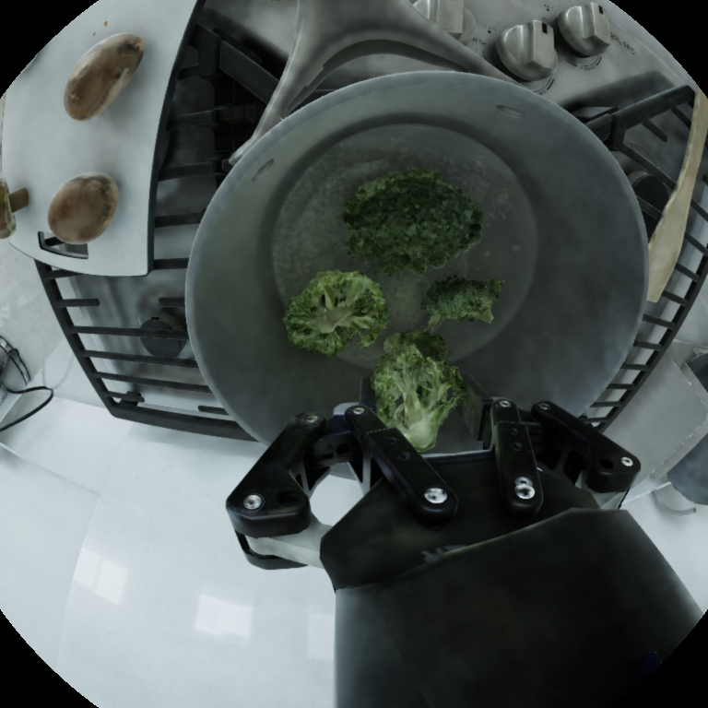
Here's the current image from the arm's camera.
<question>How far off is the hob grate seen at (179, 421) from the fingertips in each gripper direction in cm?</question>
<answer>25 left, 11 down, 12 forward</answer>
